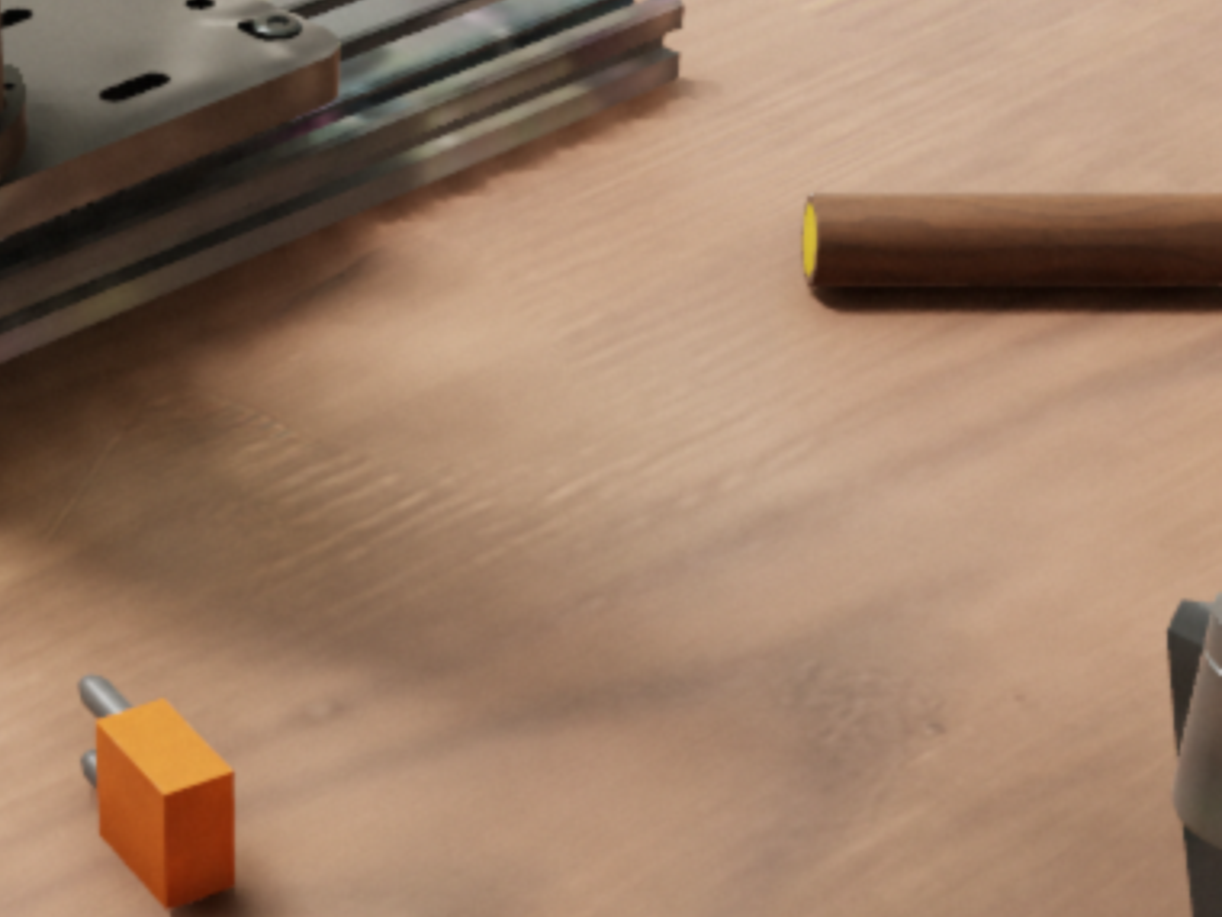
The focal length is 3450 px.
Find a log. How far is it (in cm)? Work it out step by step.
Pixel: (998, 239)
Endpoints: (1011, 193), (1011, 285)
Size in pixels = 285 - 193 = 92 px
Physical size ~ 1.8 cm
Depth = focal length * physical size / size in pixels = 3450 * 1.8 / 92 = 67.5 cm
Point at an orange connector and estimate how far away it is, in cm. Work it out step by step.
Pixel: (165, 793)
Endpoints: (139, 704), (195, 900)
Size in pixels = sqrt((195 - 139)**2 + (900 - 704)**2) = 204 px
Physical size ~ 3.1 cm
Depth = focal length * physical size / size in pixels = 3450 * 3.1 / 204 = 52.4 cm
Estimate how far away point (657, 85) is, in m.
0.756
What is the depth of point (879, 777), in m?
0.554
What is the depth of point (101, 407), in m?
0.641
